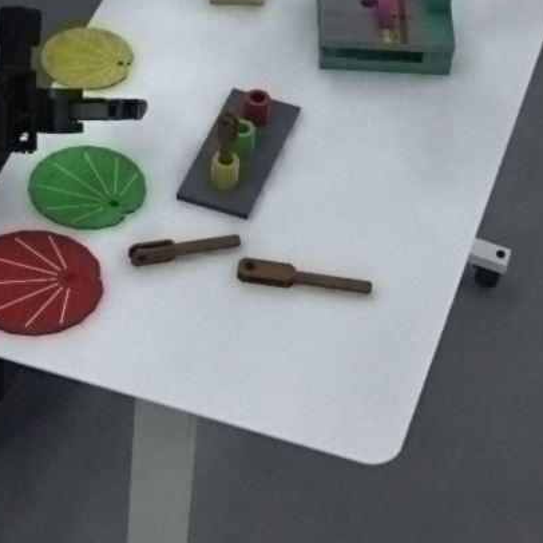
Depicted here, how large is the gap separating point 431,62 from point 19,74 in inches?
25.47

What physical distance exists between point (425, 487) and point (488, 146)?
78.7 cm

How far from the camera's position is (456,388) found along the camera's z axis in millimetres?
3690

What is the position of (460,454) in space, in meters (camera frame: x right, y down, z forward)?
(0.307, 0.296, 3.594)

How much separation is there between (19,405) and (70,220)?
0.864 metres

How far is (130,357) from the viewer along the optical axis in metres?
2.638

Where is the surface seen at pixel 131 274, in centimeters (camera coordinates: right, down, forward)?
(-17.2, 0.4, 273.1)

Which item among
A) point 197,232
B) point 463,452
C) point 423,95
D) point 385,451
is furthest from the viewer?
point 463,452

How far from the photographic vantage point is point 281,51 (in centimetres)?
304.3

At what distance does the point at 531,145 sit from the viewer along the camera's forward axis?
4.119 meters

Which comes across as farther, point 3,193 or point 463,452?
point 463,452

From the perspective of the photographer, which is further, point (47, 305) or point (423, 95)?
point (423, 95)

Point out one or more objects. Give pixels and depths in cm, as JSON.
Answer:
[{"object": "green drilling stand", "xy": [356, 51], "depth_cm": 303.6}, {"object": "yellow disc", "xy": [67, 48], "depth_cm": 300.3}, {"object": "handle", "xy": [272, 276], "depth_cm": 272.5}, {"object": "red disc", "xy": [11, 276], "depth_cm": 270.6}, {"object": "green disc", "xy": [79, 178], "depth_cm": 283.2}]

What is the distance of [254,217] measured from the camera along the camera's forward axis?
2.817 metres

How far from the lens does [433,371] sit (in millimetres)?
3712

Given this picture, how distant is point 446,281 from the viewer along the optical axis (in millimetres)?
2765

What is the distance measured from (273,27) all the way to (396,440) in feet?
2.441

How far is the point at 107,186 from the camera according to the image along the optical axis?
111.27 inches
